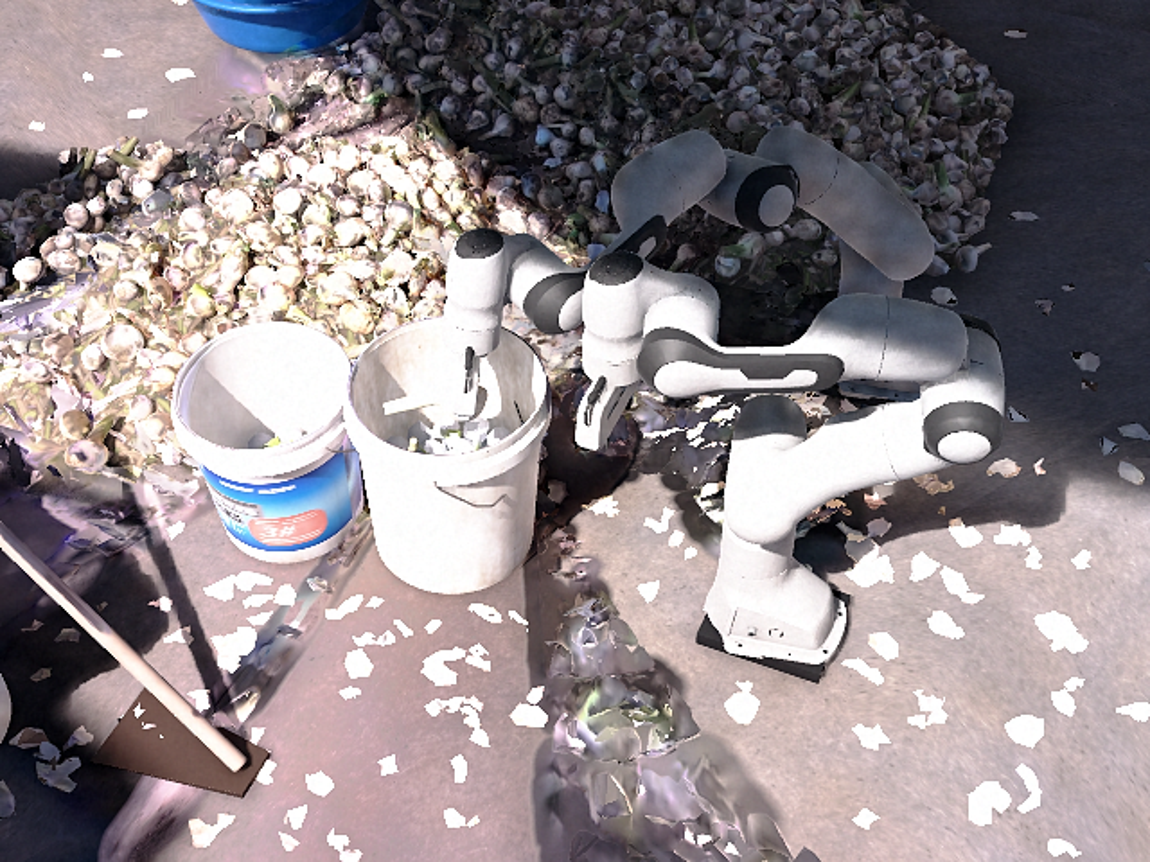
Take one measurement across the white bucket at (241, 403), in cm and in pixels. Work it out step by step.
Actual span: about 39.4 cm
Edges: (255, 323), (276, 561)
Apparent span = sqrt((276 - 255)^2 + (561 - 323)^2) = 239 px
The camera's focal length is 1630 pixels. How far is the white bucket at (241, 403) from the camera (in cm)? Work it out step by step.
Depth = focal length * actual span / apparent span = 1630 * 39.4 / 239 = 268.7 cm
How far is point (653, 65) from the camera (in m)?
3.593
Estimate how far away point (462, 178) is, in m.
3.212
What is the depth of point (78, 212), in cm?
311.2
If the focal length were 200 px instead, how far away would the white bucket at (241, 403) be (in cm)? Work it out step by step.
Depth = focal length * actual span / apparent span = 200 * 39.4 / 239 = 33.0 cm
